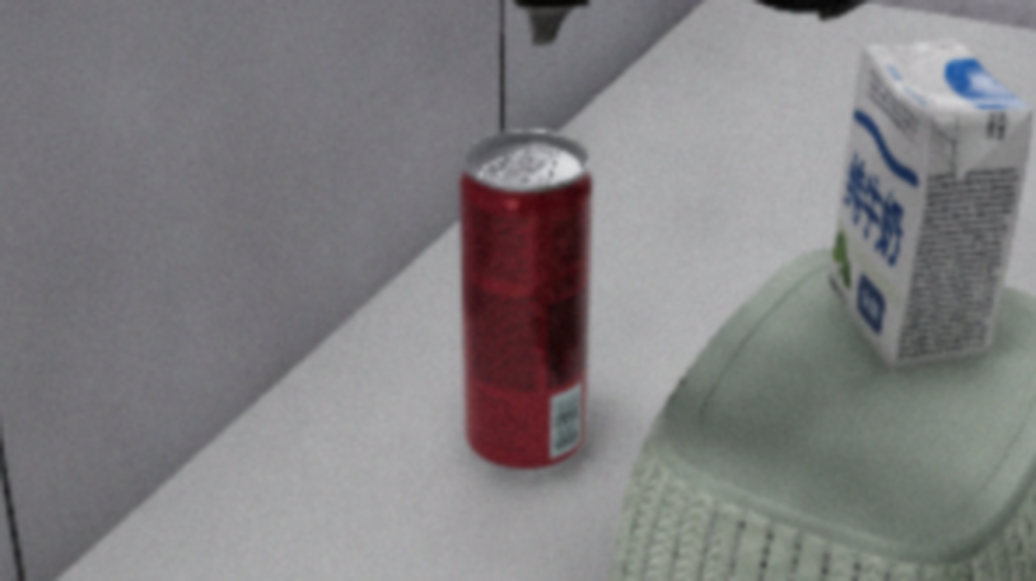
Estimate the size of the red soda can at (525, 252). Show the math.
True size: about 15.2 cm
Endpoints: (525, 130), (525, 475)
Apparent size = 475 - 130 = 345 px
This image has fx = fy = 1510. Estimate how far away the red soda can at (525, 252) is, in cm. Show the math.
Distance from the camera = focal length * true size / apparent size = 1510 * 15.2 / 345 = 66.5 cm
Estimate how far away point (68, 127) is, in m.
0.568
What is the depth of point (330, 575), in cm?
61.5
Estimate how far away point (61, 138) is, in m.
0.565
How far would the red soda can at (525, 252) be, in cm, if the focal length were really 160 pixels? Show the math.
Distance from the camera = focal length * true size / apparent size = 160 * 15.2 / 345 = 7.0 cm
